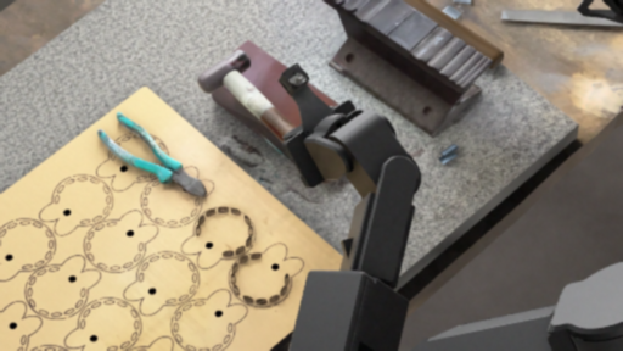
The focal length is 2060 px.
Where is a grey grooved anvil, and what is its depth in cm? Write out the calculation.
Position in the image: (386, 51)
Endpoints: (338, 15), (468, 103)
Size in the image = √((468 - 338)² + (103 - 15)²) = 157 px
Actual size ≈ 21.0 cm
Distance = focal length · actual size / size in the image = 2060 · 21.0 / 157 = 275.5 cm
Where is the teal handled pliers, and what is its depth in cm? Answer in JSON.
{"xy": [192, 184], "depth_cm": 261.5}
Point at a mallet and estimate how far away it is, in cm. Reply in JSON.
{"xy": [214, 79], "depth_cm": 259.7}
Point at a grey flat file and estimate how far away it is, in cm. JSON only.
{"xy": [538, 16], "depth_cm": 282.0}
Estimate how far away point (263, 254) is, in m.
2.568
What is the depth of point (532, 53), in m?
2.794
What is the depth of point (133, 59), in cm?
277.3
